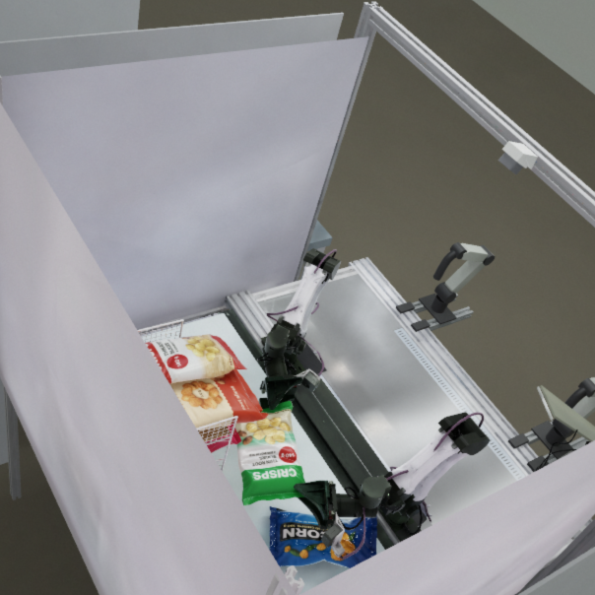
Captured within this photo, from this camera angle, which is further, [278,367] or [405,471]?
[278,367]

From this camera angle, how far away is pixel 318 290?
2.34 metres

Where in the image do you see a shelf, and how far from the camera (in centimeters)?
(213, 434), 175.8 centimeters

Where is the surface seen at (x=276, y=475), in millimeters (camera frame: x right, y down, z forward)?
(-53, 443, 1964)

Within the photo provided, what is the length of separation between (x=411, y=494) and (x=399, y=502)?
0.11 meters

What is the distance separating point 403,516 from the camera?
2142 mm

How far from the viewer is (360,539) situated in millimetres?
2035

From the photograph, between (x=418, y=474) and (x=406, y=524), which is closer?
(x=418, y=474)

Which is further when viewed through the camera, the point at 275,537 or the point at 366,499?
the point at 275,537

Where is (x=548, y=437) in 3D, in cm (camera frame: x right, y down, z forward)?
(79.5, 44.5, 251.4)

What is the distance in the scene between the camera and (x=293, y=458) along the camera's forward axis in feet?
6.59

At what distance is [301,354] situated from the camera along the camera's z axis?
254.9 centimetres

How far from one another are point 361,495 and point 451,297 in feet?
3.48

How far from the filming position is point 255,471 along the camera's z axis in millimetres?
1964

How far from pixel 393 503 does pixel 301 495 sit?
22.9cm

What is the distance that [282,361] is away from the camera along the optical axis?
2.17 m

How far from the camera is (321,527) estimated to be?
194.0 centimetres

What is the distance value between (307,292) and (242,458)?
0.52 meters
